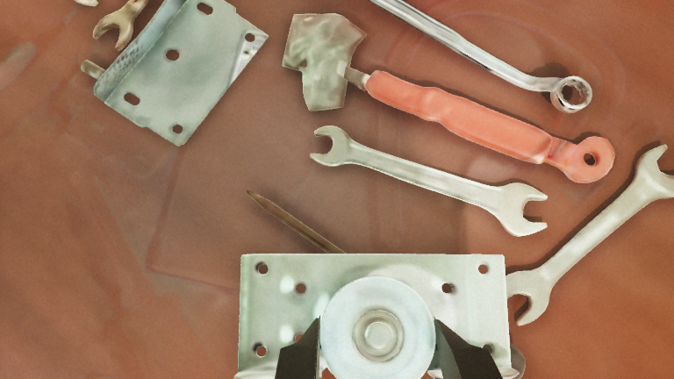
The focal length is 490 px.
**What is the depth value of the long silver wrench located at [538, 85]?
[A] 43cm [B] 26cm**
[B]

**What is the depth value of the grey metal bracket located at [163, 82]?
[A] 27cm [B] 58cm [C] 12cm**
[A]

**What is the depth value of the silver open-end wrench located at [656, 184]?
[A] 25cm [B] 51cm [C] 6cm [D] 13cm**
[A]

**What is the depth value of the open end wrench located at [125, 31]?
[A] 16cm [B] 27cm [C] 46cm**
[B]

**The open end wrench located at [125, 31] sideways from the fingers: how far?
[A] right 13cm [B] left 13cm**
[B]

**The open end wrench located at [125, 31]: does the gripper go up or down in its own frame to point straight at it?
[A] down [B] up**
[B]

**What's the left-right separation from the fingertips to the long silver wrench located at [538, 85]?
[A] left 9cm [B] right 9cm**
[B]

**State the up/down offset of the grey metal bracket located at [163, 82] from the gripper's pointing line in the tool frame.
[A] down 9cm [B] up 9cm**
[B]

